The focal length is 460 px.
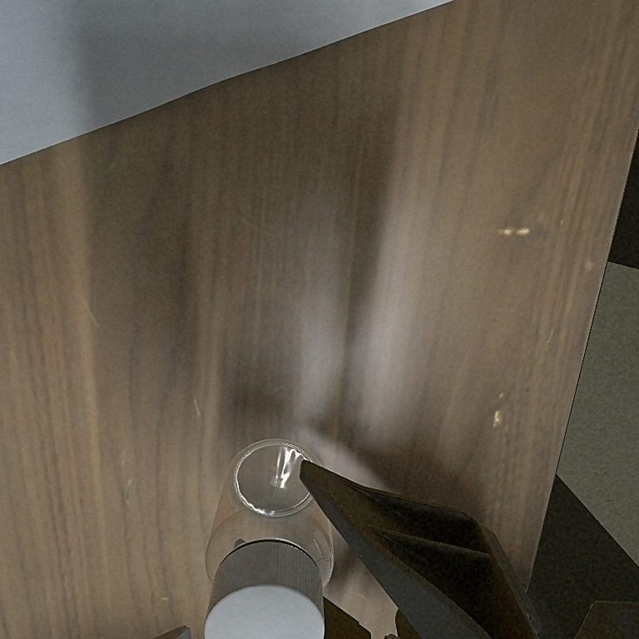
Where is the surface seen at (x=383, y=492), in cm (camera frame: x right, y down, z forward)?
(2.7, 7.3, 19.6)

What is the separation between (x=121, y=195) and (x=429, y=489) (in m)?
0.189

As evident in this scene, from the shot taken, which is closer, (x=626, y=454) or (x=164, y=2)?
(x=164, y=2)

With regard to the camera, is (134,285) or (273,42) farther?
(134,285)

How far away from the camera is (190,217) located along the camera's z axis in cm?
18.3

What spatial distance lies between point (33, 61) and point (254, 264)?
4.11 inches

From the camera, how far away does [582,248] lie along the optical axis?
7.64 inches

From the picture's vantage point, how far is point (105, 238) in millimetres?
184

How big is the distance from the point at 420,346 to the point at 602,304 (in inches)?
44.24

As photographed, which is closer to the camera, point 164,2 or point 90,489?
point 164,2

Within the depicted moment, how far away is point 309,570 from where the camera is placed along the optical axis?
150 mm

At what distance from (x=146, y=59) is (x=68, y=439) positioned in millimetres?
161

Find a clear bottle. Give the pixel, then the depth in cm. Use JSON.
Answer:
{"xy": [279, 504], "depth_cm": 16.5}

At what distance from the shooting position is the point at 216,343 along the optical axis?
0.651 feet

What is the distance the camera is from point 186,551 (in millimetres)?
228

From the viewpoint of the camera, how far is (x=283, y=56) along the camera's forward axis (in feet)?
0.548

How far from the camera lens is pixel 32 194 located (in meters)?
0.178

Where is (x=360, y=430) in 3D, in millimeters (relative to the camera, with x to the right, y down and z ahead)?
(19, 51, 214)
